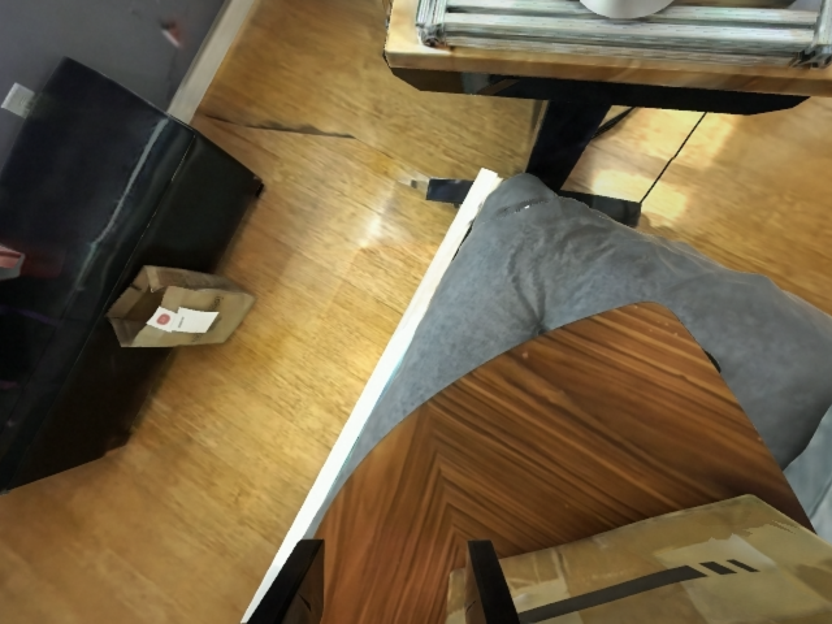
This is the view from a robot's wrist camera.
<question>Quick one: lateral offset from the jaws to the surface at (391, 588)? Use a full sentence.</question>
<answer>The off-center distance of the surface at (391, 588) from the gripper centerline is 0.6 in left.</answer>
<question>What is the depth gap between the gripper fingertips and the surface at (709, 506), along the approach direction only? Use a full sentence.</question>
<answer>Along the tool axis, the surface at (709, 506) sits beyond the tool tip by 4.5 in.</answer>
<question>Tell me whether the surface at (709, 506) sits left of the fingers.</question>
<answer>no</answer>
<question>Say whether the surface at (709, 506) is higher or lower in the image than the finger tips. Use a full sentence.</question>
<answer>In the image, the surface at (709, 506) appears higher than the finger tips.</answer>
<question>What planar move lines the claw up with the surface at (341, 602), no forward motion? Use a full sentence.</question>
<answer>The gripper is lined up with the surface at (341, 602) once it moves 2.0 in left and 5.0 in down.</answer>
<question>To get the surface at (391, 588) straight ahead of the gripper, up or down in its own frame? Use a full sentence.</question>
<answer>For pointing at the surface at (391, 588), the required vertical shift in the gripper's frame is down.</answer>
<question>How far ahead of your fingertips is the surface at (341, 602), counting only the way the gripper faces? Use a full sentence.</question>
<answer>Along the gripper's pointing direction, the surface at (341, 602) lies ahead of the fingertips by 6.2 in.</answer>
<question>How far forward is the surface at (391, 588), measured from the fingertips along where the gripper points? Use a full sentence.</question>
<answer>Measured along the approach axis, the fingertips are short of the surface at (391, 588) by 5.9 in.</answer>
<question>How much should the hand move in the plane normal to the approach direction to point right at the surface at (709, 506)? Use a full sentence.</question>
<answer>The alignment correction needed for the surface at (709, 506) in the gripper frame is 7.2 in right and 1.5 in down.</answer>
